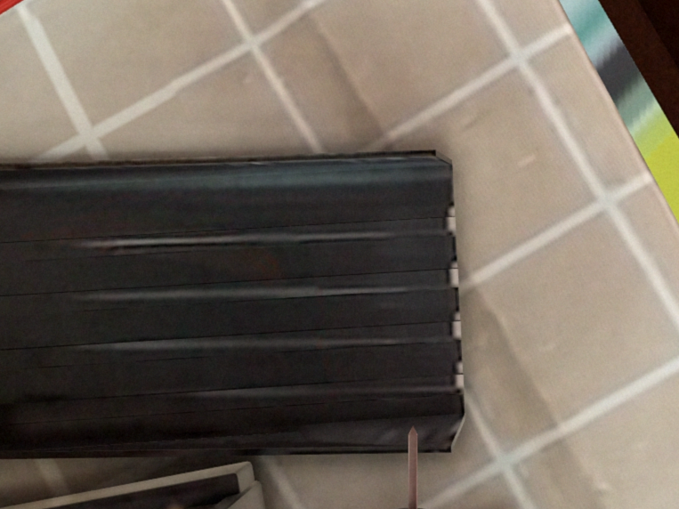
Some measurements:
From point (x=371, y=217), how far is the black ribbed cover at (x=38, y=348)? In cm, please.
8.2

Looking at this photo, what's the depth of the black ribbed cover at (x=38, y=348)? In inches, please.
8.6

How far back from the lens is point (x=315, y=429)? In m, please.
0.212

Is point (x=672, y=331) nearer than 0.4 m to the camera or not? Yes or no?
Yes

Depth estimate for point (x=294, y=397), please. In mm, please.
214

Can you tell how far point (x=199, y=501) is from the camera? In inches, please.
7.8

